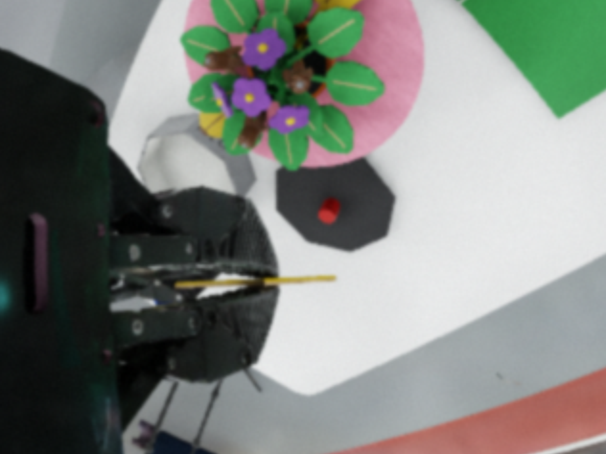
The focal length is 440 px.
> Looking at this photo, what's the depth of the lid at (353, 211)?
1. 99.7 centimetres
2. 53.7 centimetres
2.
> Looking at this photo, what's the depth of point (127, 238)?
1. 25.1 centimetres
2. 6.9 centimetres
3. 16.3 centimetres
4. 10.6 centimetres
4.
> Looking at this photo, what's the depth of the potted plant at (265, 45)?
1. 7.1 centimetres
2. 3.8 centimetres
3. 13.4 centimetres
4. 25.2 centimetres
4.
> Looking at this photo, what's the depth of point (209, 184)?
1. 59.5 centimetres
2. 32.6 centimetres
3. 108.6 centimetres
1.
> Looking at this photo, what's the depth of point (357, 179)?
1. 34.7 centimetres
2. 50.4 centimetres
2.
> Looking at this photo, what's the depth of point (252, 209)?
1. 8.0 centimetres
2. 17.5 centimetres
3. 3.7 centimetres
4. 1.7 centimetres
2.
